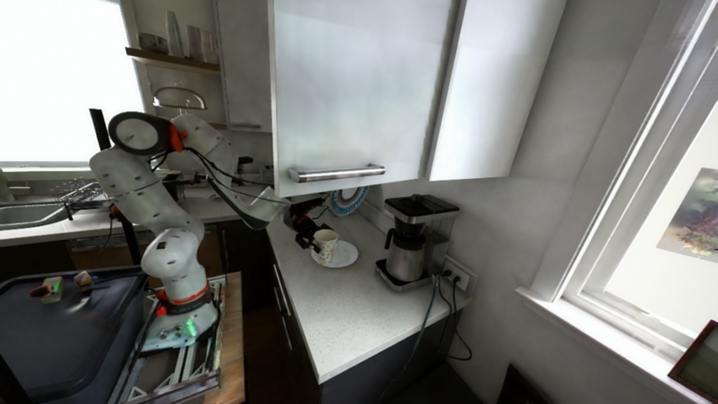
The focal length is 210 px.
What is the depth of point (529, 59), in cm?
56.5
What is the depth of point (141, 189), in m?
0.559
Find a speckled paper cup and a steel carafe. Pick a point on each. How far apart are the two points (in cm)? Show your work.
Speckled paper cup: pixel (326, 255), depth ≈ 76.8 cm
Steel carafe: pixel (401, 267), depth ≈ 84.2 cm
Difference in the image plane ≈ 29.0 cm
Depth difference = 84.2 − 76.8 = 7.4 cm
Total distance = √(difference in the image plane² + depth difference²) = √(29.0² + 7.4²) = 29.9 cm
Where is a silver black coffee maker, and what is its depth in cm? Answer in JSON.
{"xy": [433, 262], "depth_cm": 89.3}
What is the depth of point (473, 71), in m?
0.483
